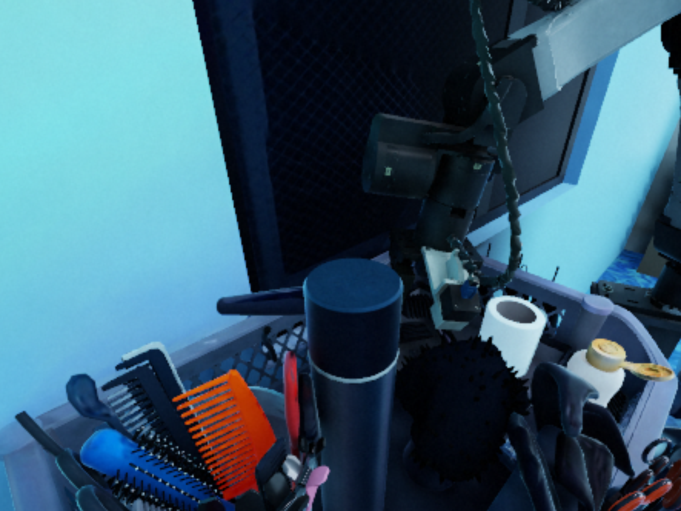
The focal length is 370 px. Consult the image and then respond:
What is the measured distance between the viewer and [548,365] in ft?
0.814

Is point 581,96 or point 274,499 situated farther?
point 581,96

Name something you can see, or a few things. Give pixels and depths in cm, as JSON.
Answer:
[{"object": "black comb", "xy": [176, 430], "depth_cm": 22.7}]

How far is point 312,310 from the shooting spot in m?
0.189

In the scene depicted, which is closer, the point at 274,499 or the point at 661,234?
the point at 274,499

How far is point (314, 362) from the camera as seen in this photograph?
0.208m

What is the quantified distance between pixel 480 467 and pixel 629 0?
0.396 metres

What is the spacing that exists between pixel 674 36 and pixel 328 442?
519 millimetres

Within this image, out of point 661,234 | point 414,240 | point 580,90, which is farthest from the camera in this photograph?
point 580,90

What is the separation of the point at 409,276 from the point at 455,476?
0.216 meters

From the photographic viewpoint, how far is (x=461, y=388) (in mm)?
252

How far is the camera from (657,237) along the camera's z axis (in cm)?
49.4

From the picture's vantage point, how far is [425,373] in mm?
278

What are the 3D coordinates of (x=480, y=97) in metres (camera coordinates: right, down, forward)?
(0.122, -0.133, 0.325)

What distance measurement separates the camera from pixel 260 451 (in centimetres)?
22.7

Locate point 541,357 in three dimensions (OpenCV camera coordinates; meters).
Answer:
(0.272, 0.138, 0.462)

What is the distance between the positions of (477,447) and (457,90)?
12.02 inches

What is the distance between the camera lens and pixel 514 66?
318mm
